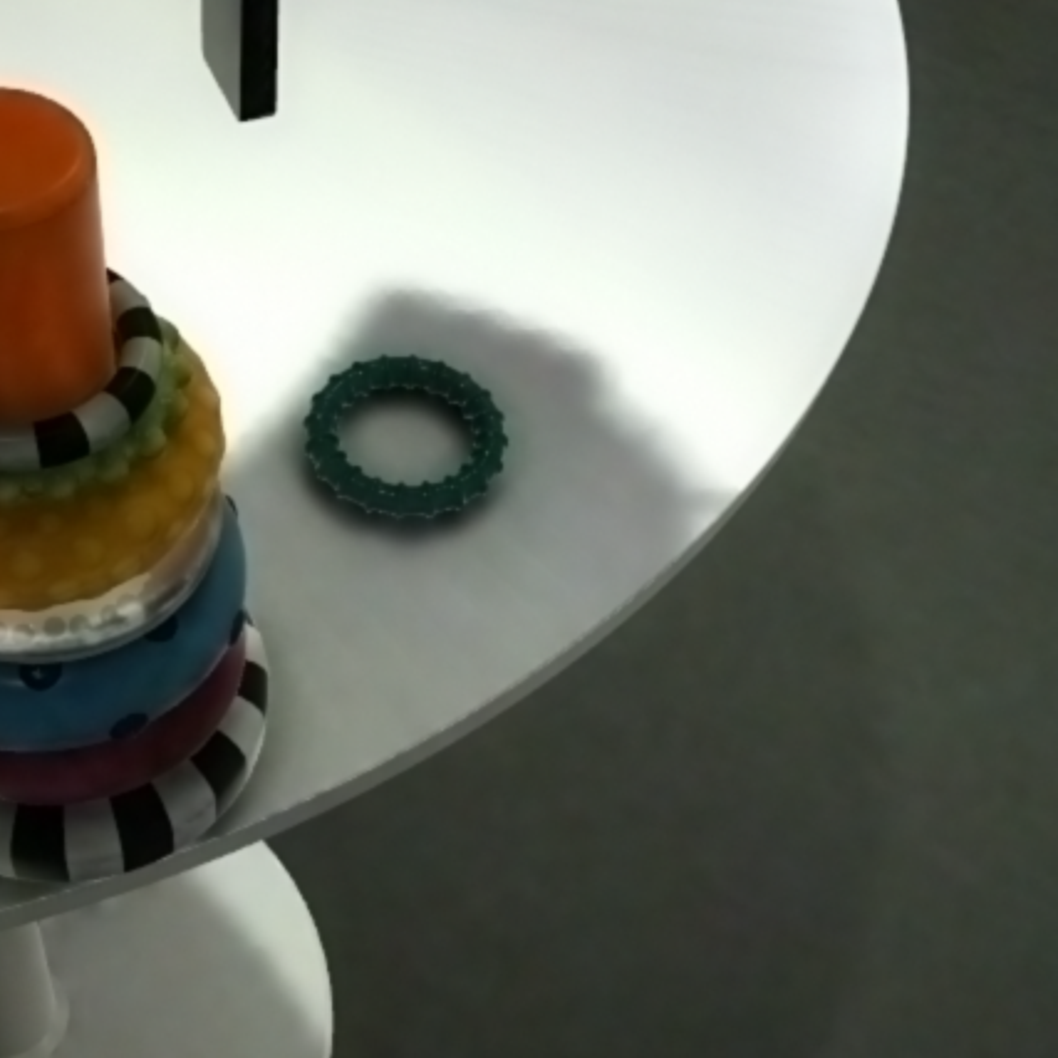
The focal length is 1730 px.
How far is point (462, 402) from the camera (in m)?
0.54
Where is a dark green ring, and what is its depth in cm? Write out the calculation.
Location: (479, 397)
Opposite edges: (307, 436), (505, 436)
Size in pixels = 505 - 307 = 198 px
Actual size ~ 6.0 cm
Distance from the camera = focal length * actual size / size in pixels = 1730 * 6.0 / 198 = 52.4 cm
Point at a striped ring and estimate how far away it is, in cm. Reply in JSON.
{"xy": [139, 390], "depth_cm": 35.3}
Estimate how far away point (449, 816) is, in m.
1.61
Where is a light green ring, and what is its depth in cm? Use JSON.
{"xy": [1, 486], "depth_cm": 34.5}
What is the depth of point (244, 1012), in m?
1.46
